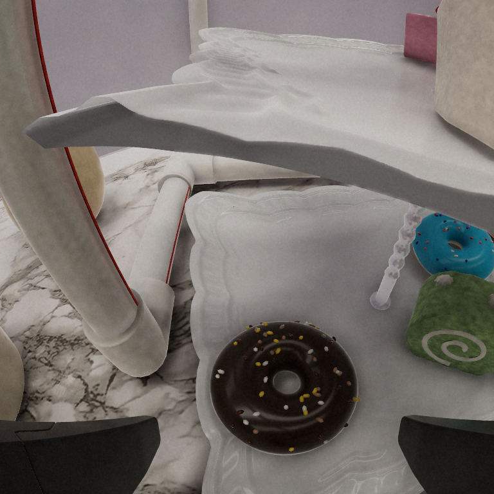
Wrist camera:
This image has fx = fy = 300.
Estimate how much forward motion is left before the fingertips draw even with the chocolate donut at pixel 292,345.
2.1 inches
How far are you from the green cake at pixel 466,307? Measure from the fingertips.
4.1 inches
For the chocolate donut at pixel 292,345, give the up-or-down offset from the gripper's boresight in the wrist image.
0.6 inches up
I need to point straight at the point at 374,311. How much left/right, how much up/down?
2.3 inches to the right; 0.9 inches up
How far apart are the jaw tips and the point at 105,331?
3.2 inches
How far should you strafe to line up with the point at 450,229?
5.0 inches to the right
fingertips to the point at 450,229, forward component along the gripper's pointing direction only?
4.5 inches
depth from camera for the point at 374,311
6.8 inches
